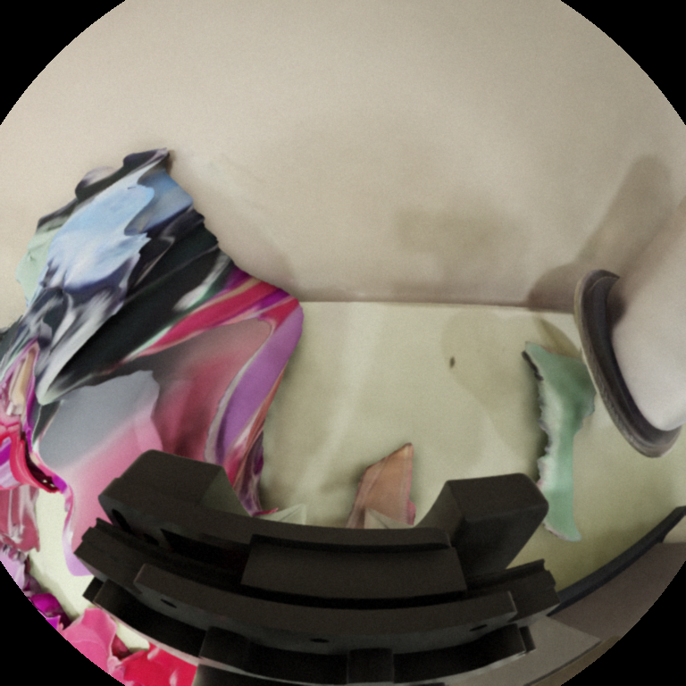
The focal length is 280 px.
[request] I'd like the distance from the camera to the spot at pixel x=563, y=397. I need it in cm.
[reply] 15.4 cm from the camera.
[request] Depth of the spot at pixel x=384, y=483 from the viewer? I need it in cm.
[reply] Estimated at 14.7 cm.
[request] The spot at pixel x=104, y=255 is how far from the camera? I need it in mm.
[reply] 85 mm.
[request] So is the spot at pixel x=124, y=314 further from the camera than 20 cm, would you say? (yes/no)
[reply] no
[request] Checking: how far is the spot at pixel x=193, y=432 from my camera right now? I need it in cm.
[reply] It's 10.2 cm away.
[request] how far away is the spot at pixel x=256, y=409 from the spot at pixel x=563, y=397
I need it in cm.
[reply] Close to 20.4 cm.
